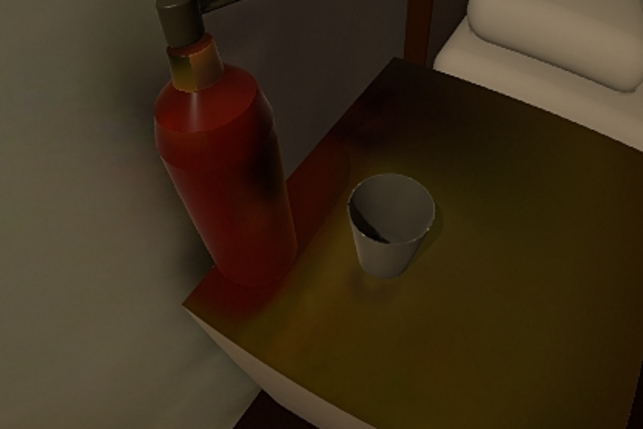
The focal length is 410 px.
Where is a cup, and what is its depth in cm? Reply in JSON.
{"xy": [383, 249], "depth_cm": 31.0}
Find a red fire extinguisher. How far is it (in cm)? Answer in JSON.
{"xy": [201, 113], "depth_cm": 22.6}
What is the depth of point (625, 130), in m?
0.638
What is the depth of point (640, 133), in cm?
62.5
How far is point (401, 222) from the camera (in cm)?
38.1
